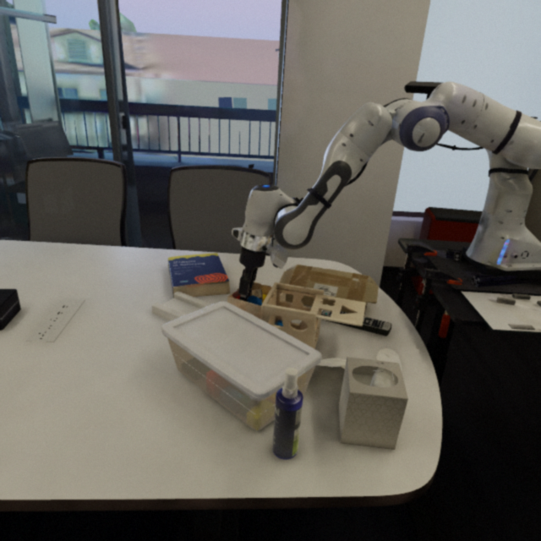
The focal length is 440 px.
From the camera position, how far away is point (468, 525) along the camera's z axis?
155.5 cm

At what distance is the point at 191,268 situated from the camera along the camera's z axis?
150.5 cm

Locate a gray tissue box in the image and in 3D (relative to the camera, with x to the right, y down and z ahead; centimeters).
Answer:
(382, 405), at (21.3, 25.7, 83.7)

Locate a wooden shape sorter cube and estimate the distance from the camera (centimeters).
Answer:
(304, 331), 110.0 centimeters

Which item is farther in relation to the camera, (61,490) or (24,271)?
(24,271)

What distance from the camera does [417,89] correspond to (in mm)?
1646

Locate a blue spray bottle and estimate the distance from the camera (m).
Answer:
(287, 425), 0.804 m

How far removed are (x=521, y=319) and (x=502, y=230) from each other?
275 mm

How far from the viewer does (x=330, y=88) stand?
264.2cm

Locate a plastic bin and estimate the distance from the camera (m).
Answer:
(220,385), 0.930 m

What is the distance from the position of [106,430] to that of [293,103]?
2.286 meters

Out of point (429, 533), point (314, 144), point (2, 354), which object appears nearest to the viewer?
point (2, 354)

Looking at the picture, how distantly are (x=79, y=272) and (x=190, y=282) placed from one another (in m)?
0.431

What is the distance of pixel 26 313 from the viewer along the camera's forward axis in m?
1.274

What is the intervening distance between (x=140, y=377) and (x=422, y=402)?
2.162 feet

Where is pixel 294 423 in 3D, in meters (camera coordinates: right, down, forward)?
(0.044, 0.281, 0.806)

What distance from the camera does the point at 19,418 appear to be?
904 millimetres

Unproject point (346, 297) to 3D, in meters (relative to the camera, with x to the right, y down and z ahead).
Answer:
(0.235, 0.083, 1.365)

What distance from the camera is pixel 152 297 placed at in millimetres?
1396

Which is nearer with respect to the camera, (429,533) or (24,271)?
(429,533)

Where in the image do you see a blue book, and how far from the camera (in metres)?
(190, 281), 1.412 metres

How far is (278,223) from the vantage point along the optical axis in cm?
111.9
